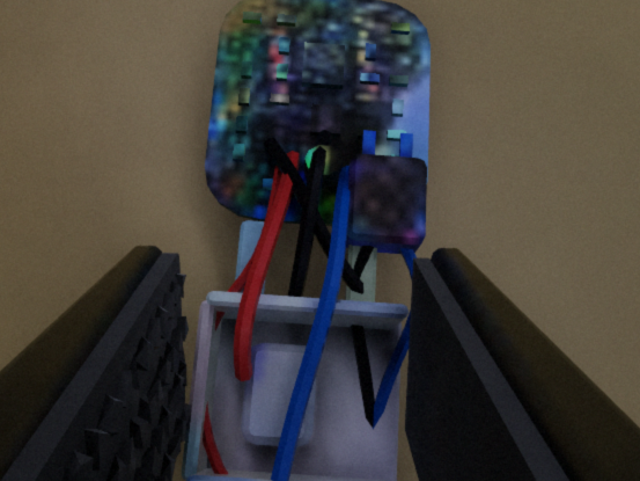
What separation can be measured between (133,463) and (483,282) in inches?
1.55

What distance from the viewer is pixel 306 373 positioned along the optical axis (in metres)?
0.089

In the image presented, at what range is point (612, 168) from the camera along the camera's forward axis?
150 mm

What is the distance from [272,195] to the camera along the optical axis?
4.28 inches

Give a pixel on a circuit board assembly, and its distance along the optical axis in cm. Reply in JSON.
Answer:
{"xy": [318, 135], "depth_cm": 11.2}

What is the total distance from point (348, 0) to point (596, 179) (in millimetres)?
68

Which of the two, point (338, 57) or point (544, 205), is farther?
point (544, 205)

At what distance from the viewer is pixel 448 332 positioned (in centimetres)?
6.6

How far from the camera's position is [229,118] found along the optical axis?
0.379 feet

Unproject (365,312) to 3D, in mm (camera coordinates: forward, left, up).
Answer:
(95, -6, -10)

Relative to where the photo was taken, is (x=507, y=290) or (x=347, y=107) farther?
(x=507, y=290)

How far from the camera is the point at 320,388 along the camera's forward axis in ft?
0.343

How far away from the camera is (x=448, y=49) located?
156 mm

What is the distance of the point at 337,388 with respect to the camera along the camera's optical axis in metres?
0.105

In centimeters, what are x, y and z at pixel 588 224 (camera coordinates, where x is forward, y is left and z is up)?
(14.7, -5.7, 0.3)

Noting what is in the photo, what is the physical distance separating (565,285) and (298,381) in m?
0.077
